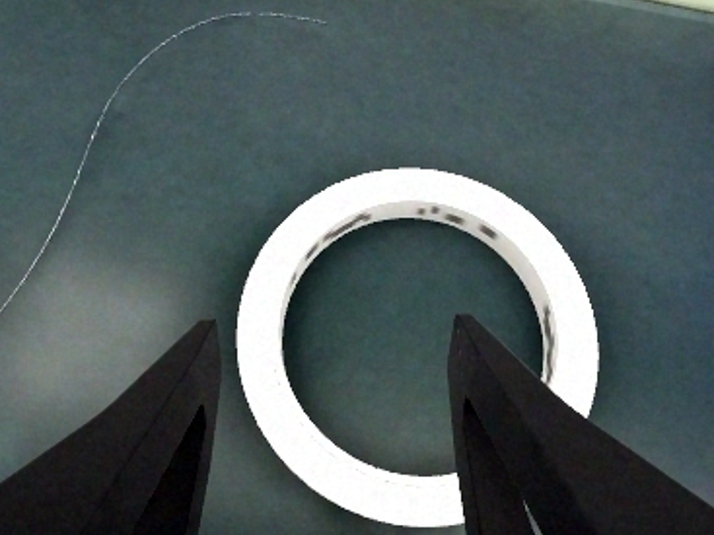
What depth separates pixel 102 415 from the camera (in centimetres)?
8.0

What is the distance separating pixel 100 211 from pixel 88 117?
35mm

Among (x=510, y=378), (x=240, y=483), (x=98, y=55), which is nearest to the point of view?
(x=510, y=378)

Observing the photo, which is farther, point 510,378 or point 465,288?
point 465,288

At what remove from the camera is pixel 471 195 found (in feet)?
0.610

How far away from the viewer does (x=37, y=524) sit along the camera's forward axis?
0.061 meters

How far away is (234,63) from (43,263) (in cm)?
9.1

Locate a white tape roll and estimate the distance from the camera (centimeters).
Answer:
(572,306), 17.5 centimeters

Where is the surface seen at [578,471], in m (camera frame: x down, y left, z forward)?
(0.021, -0.023, 0.067)

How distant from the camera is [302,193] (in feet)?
0.651

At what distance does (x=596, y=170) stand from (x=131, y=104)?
0.158m

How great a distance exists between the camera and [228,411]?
0.175 m

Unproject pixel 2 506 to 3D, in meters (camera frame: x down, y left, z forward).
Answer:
(0.023, 0.034, 0.063)

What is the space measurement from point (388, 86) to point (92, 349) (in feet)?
0.414

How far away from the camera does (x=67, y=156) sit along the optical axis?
0.655ft

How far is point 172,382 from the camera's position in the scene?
8.8cm

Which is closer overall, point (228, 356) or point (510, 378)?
point (510, 378)

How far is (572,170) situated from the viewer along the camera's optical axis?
0.205 m
